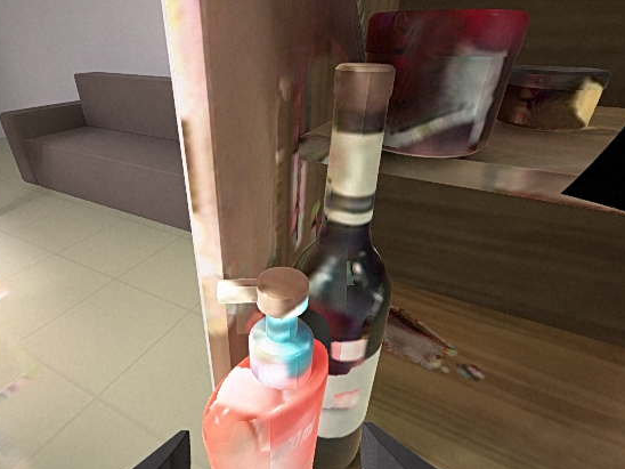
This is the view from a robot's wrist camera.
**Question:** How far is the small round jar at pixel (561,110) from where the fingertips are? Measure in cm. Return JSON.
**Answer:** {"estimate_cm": 26.5}

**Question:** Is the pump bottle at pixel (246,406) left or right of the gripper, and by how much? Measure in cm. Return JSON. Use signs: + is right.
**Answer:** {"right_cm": -1.2}

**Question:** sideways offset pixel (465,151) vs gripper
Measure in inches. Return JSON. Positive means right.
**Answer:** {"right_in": 3.9}

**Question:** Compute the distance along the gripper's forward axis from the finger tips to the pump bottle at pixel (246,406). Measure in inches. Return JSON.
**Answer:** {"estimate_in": 1.4}

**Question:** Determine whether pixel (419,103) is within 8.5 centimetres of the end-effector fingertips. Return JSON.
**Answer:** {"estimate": false}

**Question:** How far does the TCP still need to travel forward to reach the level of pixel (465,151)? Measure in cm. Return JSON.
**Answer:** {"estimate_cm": 8.5}

